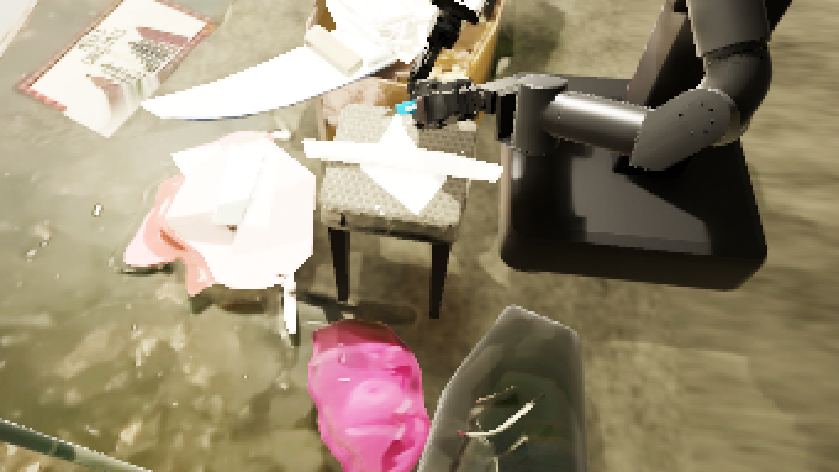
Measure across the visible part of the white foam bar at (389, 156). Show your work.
Physical size ≈ 43.0 cm
Endpoints: (303, 145), (503, 171)
Size in pixels = √((503 − 303)² + (171 − 145)²) = 202 px
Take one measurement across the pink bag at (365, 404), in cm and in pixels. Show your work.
Physical size ≈ 24.8 cm
Endpoints: (318, 417), (421, 390)
Size in pixels = √((421 − 318)² + (417 − 390)²) = 106 px
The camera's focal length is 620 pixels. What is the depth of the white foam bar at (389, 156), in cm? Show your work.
Distance = focal length × physical size ÷ size in pixels = 620 × 43.0 ÷ 202 = 132.0 cm
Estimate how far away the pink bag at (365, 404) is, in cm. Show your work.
Distance = focal length × physical size ÷ size in pixels = 620 × 24.8 ÷ 106 = 145.1 cm
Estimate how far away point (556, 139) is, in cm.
102.3
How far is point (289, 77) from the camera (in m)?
1.511
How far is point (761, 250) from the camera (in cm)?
142.6
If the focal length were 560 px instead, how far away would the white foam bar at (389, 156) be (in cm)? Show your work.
Distance = focal length × physical size ÷ size in pixels = 560 × 43.0 ÷ 202 = 119.2 cm
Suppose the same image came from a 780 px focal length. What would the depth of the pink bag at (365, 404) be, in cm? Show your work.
Distance = focal length × physical size ÷ size in pixels = 780 × 24.8 ÷ 106 = 182.5 cm
